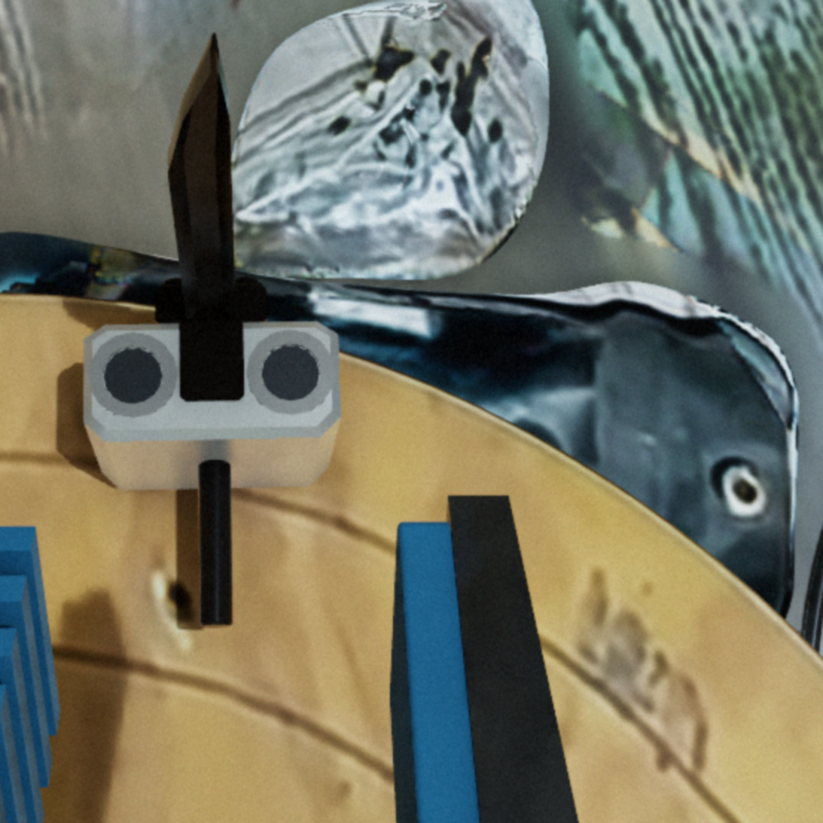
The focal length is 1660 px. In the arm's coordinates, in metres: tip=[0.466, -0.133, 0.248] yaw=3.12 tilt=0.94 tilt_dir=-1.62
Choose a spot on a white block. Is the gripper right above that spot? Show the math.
White block: at (270, 415)
Where the gripper would land: (227, 746)
Offset right in the image: about 0.005 m
Offset up in the image: about 0.043 m
Image right, in the arm's axes = (cos(yaw), sin(yaw)) = (cos(3.12), sin(3.12)) = (-1.000, 0.022)
Image up, in the arm's axes = (-sin(yaw), cos(yaw)) = (-0.022, -1.000)
Move = offset right * image right + offset up * image up = 0.005 * (-1.000, 0.022) + 0.043 * (-0.022, -1.000) = (-0.006, -0.043) m
Target = tip + move = (0.466, -0.133) + (-0.006, -0.043) = (0.460, -0.176) m
Distance to move = sqrt((-0.006)^2 + (-0.043)^2) = 0.043 m
Lined up (within 0.02 m)? 0.043 >= 0.02, so no
